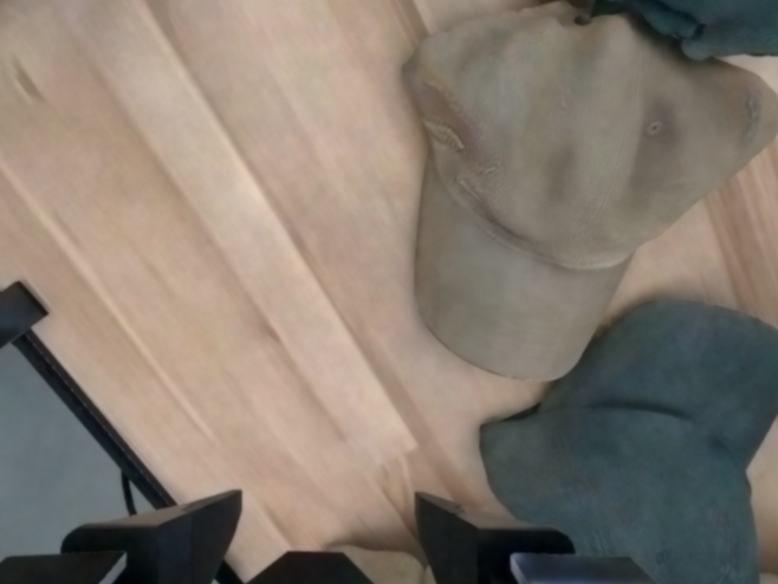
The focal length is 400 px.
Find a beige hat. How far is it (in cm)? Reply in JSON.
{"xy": [627, 138], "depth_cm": 19.7}
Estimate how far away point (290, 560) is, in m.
0.102
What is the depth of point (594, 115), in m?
0.196
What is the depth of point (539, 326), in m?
0.241
